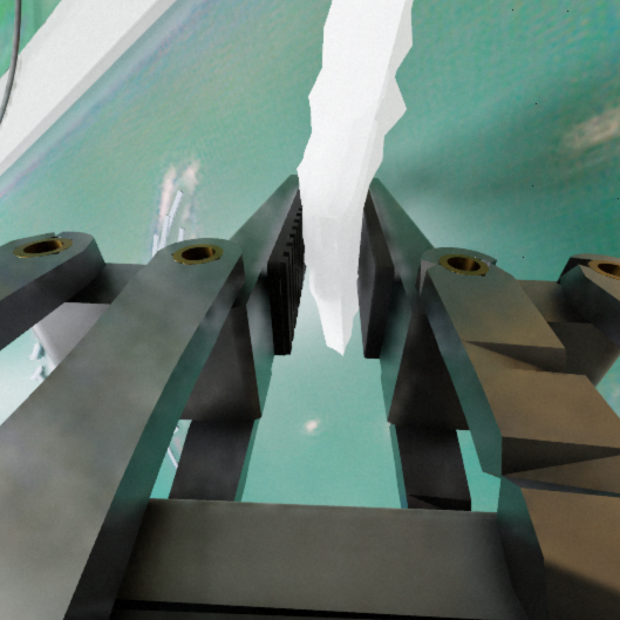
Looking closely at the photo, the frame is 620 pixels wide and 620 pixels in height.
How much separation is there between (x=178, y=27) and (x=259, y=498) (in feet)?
0.98

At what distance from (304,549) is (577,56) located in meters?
0.17

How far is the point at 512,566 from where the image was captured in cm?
1.6

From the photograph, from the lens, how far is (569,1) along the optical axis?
103 mm

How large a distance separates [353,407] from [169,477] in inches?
7.58

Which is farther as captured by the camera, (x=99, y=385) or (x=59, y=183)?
(x=59, y=183)

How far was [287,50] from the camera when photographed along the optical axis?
0.14 meters

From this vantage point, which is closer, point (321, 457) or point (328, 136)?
point (328, 136)

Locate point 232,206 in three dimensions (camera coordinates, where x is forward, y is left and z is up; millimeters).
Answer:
(178, 41, 57)

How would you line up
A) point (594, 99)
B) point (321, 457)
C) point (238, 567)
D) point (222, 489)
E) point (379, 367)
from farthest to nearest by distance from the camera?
1. point (321, 457)
2. point (379, 367)
3. point (594, 99)
4. point (222, 489)
5. point (238, 567)

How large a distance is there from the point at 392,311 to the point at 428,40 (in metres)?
0.13

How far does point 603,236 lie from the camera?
0.12 metres

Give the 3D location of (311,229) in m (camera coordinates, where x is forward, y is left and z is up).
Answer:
(0.068, -0.001, 0.017)

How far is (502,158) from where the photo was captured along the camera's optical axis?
123 millimetres

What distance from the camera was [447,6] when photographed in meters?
0.12

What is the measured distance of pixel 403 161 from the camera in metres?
0.14

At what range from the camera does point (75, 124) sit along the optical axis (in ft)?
0.67

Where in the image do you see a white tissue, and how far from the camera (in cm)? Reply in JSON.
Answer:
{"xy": [367, 113], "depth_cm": 5.3}
